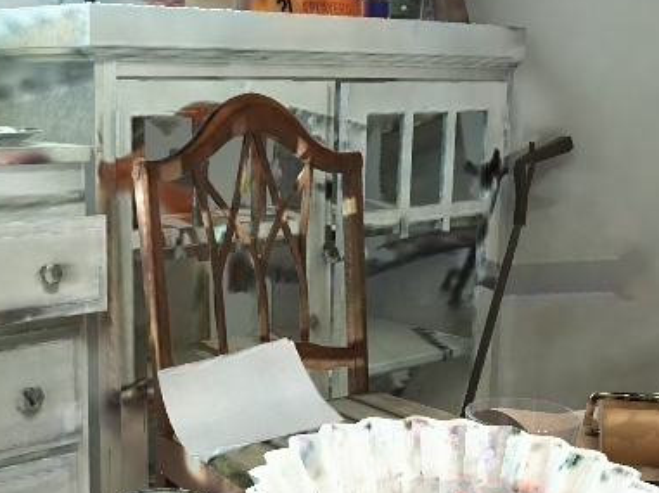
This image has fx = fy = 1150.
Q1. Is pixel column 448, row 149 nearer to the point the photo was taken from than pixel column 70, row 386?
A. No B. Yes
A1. A

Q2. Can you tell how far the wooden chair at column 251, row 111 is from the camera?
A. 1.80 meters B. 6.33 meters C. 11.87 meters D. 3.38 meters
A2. A

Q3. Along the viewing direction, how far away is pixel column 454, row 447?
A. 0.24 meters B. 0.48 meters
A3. B

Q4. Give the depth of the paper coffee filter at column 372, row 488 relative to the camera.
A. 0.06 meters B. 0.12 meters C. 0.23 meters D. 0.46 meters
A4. D

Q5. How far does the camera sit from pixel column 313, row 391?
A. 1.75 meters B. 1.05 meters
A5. A

